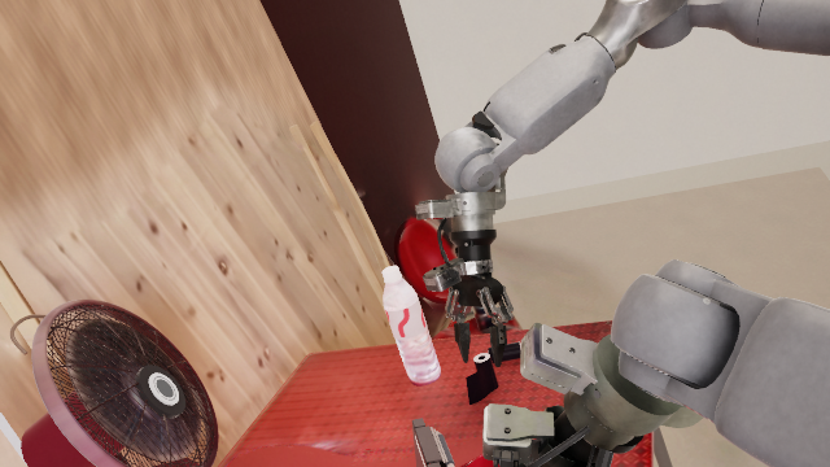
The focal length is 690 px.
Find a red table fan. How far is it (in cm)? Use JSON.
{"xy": [94, 358], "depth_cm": 87.2}
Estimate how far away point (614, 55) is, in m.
0.99
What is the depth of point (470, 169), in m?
0.98
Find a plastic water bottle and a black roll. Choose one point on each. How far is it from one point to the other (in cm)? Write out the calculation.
Plastic water bottle: at (413, 357), depth ~ 121.0 cm
Black roll: at (486, 384), depth ~ 114.5 cm
Gap in the image plane ~ 12.8 cm
Depth gap = 121.0 - 114.5 = 6.5 cm
Distance = sqrt(gap in the image plane**2 + depth gap**2) = sqrt(12.8**2 + 6.5**2) = 14.4 cm
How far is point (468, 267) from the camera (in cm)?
99.1
